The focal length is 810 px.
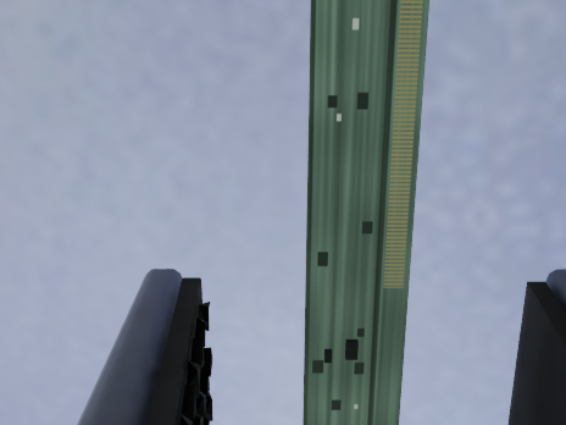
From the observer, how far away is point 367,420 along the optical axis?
0.103 m

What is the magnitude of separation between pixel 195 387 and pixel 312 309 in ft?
0.081

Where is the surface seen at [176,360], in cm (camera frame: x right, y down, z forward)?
(-1.0, 1.3, 7.3)

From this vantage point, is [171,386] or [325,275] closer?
[171,386]

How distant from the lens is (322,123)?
8.8 cm

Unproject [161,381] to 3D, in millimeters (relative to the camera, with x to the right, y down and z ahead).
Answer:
(-10, 15, 70)

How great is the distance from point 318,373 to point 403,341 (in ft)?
0.036

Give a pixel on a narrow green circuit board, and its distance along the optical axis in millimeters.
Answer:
(362, 373), 101 millimeters

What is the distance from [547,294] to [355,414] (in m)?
0.031

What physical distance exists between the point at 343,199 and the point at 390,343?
2.0 centimetres

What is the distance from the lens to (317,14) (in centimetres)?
8.4

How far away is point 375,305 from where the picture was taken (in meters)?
0.097

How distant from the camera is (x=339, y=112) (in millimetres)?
88

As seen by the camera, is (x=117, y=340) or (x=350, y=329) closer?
(x=117, y=340)

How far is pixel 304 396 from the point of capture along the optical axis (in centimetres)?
10.2

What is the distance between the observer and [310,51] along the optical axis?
0.085 meters

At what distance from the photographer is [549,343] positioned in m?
0.081
